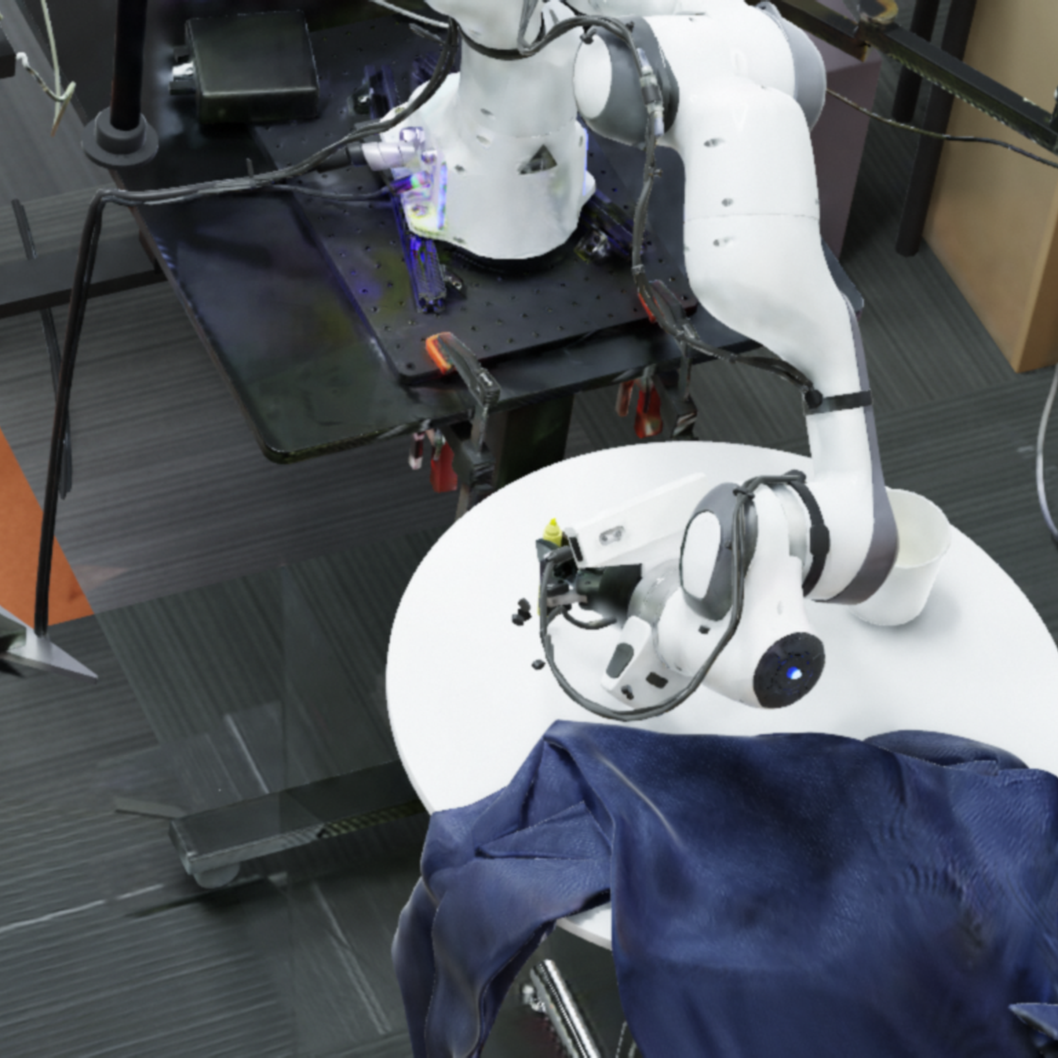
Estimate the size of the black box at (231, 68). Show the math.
Real span ≈ 13.5 cm
Endpoints: (172, 73), (315, 63)
Apparent span = √((315 − 172)² + (73 − 63)²) = 143 px
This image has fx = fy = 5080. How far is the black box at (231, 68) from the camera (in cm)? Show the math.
Depth = focal length × real span ÷ apparent span = 5080 × 13.5 ÷ 143 = 479.6 cm
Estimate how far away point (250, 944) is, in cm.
508.7
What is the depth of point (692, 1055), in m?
4.205
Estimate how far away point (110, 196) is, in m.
4.707
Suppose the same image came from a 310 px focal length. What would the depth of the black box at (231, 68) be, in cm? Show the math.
Depth = focal length × real span ÷ apparent span = 310 × 13.5 ÷ 143 = 29.3 cm
